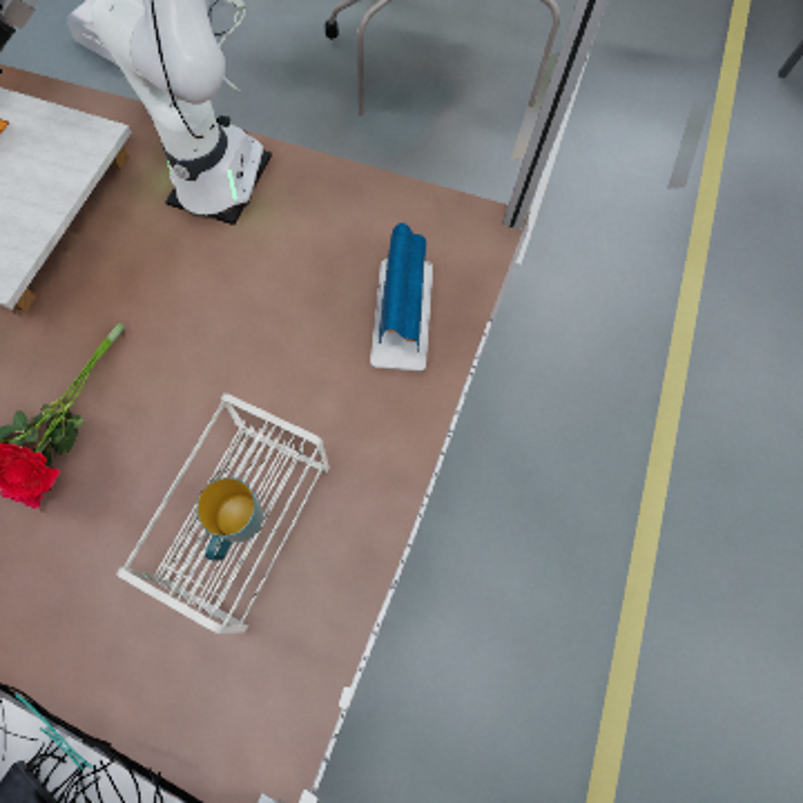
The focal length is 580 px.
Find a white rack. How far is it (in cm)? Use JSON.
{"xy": [235, 627], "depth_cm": 87.2}
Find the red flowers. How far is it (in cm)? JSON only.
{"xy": [25, 476], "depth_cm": 94.8}
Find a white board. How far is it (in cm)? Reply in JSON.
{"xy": [25, 197], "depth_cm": 121.4}
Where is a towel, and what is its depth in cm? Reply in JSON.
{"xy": [395, 308], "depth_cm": 100.3}
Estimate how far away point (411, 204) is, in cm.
123.2
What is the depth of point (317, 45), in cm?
241.8
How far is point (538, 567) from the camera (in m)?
1.637
